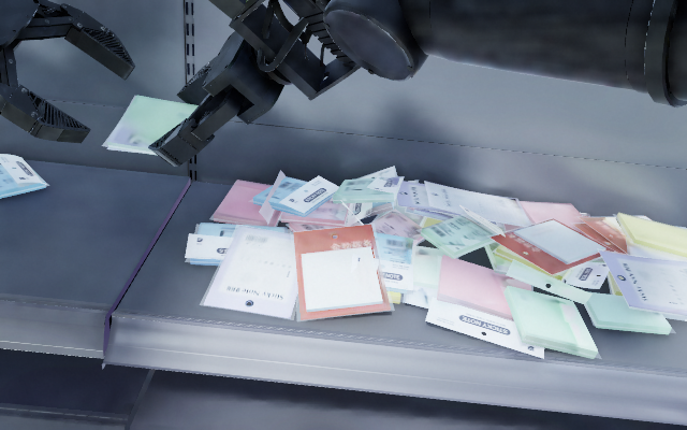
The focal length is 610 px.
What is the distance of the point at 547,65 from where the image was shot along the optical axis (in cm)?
33.1

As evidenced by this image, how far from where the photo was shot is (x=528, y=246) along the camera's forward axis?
705mm

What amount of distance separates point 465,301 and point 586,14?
1.220 feet

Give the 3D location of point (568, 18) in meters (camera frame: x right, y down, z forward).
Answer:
(0.112, -0.098, 0.305)

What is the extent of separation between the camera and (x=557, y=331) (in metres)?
0.594

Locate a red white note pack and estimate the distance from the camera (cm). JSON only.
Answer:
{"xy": [565, 243], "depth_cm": 71.8}

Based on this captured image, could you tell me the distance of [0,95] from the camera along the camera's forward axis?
560mm

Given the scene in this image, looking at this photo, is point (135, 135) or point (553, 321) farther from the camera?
point (135, 135)

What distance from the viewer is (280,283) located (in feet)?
2.074

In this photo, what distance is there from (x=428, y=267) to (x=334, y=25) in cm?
34.0

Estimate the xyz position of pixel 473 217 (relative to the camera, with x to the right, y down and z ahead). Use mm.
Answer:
(160, 3, 750)

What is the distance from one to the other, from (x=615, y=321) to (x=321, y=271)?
30.8cm

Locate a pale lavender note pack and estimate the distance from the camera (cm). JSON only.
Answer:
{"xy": [269, 259], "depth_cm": 65.9}

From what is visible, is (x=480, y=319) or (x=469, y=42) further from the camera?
(x=480, y=319)

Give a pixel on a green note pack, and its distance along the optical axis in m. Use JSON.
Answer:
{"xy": [350, 188], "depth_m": 0.779}

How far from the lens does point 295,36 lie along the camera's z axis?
50.5cm

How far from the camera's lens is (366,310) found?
603 millimetres

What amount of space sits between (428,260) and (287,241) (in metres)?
0.163

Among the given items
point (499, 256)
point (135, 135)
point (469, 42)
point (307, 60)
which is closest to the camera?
point (469, 42)

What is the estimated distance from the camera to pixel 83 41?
2.134ft
